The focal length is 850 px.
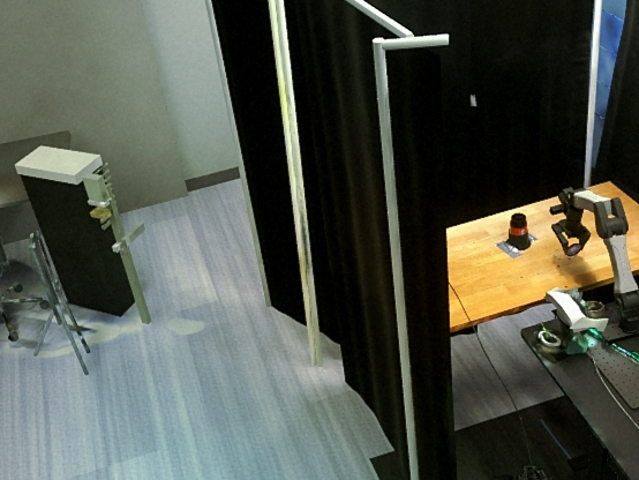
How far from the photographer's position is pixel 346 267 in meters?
3.649

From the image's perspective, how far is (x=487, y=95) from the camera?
12.344ft

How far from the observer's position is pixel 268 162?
13.479 feet

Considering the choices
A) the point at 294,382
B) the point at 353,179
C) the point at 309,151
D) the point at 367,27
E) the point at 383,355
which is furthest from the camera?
the point at 294,382

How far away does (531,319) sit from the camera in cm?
446.4

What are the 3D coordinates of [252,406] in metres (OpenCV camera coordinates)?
(-0.332, 0.821, 4.181)

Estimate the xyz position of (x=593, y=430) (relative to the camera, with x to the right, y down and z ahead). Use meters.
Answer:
(0.880, 0.613, 2.751)

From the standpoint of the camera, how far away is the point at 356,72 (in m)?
2.788

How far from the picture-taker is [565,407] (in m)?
3.942

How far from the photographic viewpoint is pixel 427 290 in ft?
9.160

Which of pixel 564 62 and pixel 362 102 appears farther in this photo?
pixel 564 62

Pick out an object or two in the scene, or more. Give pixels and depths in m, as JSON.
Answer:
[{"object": "white vr headset", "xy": [578, 309], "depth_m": 2.916}]

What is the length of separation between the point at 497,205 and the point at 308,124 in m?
1.038

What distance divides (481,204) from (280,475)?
62.02 inches

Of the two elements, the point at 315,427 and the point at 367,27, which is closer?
the point at 367,27

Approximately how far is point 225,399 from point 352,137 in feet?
5.767

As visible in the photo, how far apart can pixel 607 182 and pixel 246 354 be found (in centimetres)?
199.2

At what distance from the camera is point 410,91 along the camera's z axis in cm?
241.9
